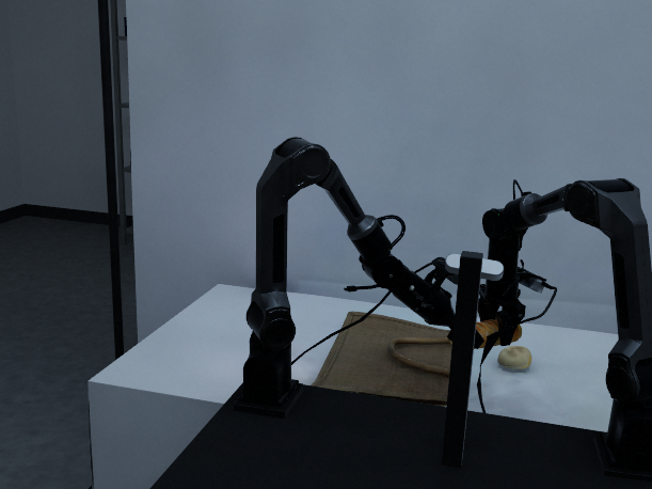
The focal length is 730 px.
Q: Estimate how far the spot at [623, 414] lies from the spot at [369, 234] in the physical scene. Measure in m. Just the number.
A: 0.49
Q: Need depth of the spot at [623, 414] from the camera. Measure in m. Just the number.
A: 1.08
Q: how much behind the spot at [430, 406] is the spot at [111, 207]
Measure in m. Just the number.
A: 0.98
